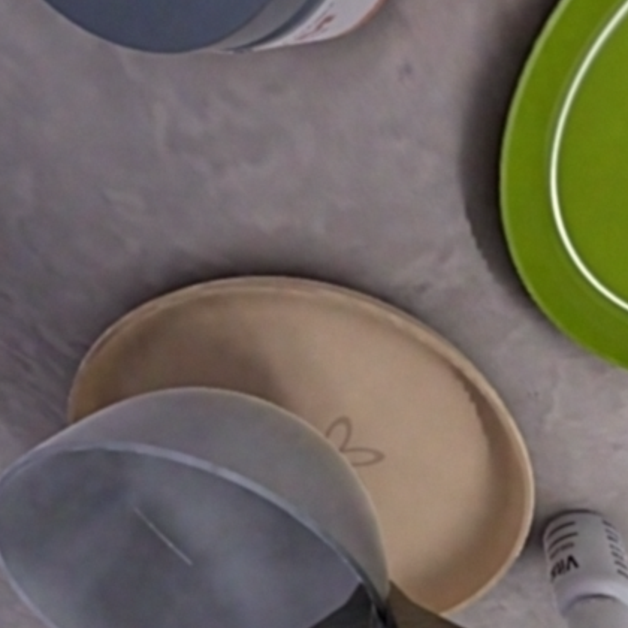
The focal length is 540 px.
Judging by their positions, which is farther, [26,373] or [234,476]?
[26,373]

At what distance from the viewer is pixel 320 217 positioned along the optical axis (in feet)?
0.66

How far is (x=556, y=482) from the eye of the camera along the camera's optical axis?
232 mm

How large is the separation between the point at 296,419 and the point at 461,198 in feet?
0.31

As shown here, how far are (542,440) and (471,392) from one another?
0.04m

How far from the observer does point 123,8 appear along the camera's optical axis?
79 millimetres

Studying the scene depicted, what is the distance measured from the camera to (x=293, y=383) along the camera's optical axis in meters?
0.23

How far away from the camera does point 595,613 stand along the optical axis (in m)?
0.20

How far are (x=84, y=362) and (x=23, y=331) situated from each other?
5.8cm

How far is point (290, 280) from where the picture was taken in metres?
0.19

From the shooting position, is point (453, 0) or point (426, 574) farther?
point (426, 574)

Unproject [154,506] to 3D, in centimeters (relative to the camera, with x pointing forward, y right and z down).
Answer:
(22.1, -6.4, 7.8)

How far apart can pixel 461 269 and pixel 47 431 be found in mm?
225

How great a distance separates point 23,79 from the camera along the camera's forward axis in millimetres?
202

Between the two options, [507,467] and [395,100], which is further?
[507,467]

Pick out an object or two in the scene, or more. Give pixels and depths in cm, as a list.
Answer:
- small white pill bottle (598,568): 20.7 cm

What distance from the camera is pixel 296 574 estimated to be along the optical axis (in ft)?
0.71

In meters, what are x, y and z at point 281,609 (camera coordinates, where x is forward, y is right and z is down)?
(0.212, -0.012, 0.118)
